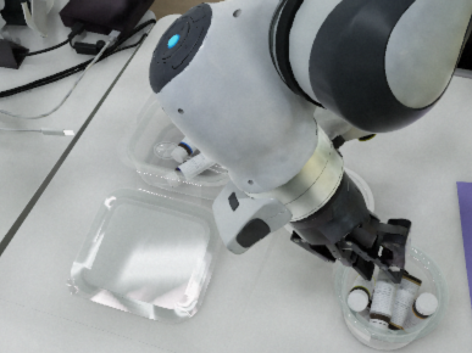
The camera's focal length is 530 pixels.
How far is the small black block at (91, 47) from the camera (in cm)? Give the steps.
Actual size ≈ 5.1 cm
Edges: (74, 49), (102, 47)
Size in the image = √((102 - 74)² + (49 - 47)²) = 28 px
Depth = focal length × actual size / size in the image = 530 × 5.1 / 28 = 96.5 cm
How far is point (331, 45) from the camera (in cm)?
32.5
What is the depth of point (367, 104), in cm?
33.3
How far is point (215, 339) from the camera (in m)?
0.633
